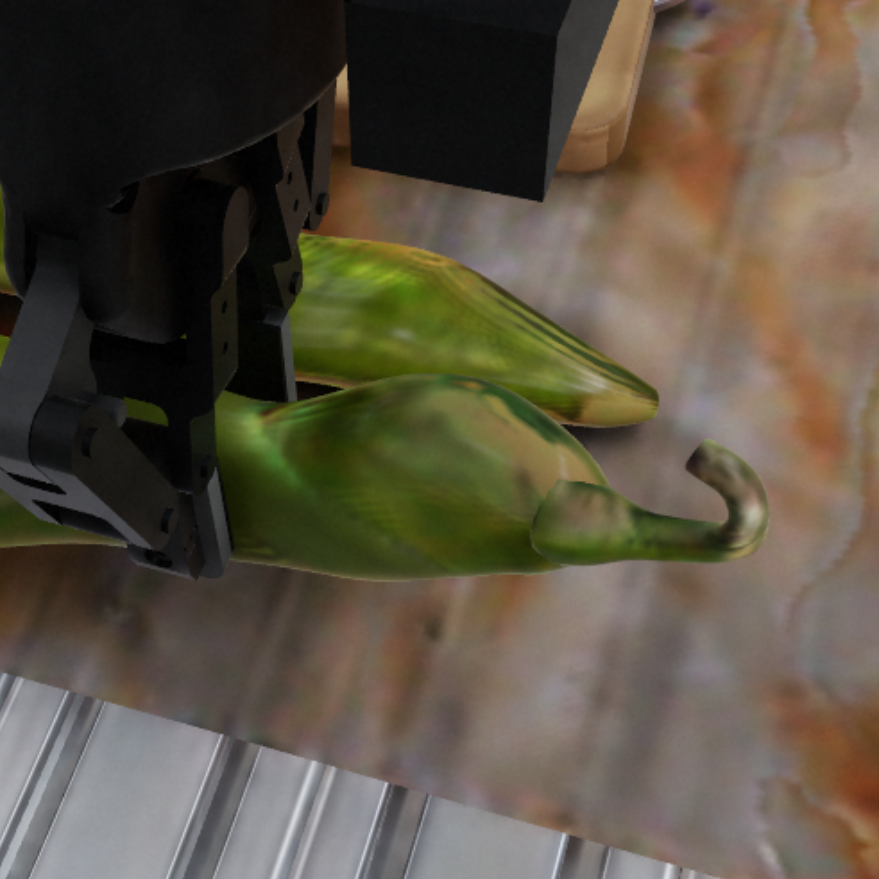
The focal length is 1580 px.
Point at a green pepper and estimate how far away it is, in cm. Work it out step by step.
Location: (477, 453)
Edge pixels: (487, 381), (497, 574)
Span in the image = sqrt((497 - 487)^2 + (574 - 381)^2) = 193 px
Physical span ≈ 3.8 cm
Distance = focal length * physical span / span in the image = 1580 * 3.8 / 193 = 31.1 cm
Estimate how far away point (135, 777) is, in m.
0.360
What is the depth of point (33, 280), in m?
0.253
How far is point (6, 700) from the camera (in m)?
0.377
